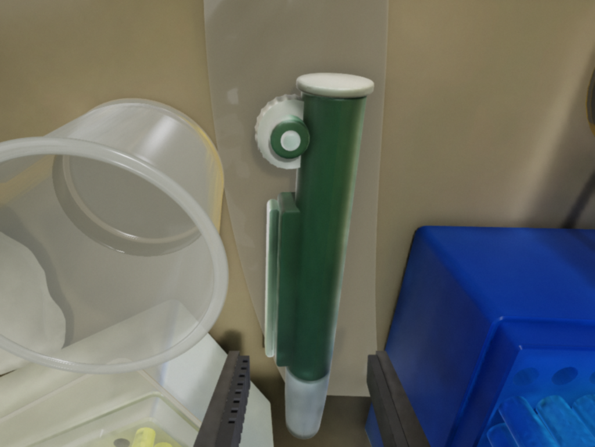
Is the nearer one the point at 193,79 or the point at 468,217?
the point at 193,79

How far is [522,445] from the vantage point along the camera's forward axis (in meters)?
0.106

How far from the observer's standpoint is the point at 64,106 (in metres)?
0.127

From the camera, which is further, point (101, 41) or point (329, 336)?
point (329, 336)

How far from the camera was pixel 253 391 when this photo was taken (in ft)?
0.629

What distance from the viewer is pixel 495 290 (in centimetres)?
12.4

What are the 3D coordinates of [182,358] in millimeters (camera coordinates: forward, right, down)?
(149, -43, 51)

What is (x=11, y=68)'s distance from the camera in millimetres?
121

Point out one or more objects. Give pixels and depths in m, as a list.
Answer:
- small plastic beaker [86, 279]: 0.124 m
- green pipette pump [315, 148]: 0.121 m

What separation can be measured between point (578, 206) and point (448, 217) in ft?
0.183

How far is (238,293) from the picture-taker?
0.170 m

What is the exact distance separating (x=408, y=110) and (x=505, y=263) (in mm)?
63

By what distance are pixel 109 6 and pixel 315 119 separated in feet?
0.223

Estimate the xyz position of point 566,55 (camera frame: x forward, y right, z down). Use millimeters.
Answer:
(135, 91, -57)

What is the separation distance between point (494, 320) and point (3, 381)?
19.8cm

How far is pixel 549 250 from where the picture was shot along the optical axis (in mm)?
150

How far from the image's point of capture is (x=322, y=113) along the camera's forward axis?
0.115 metres

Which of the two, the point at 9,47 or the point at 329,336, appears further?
the point at 329,336
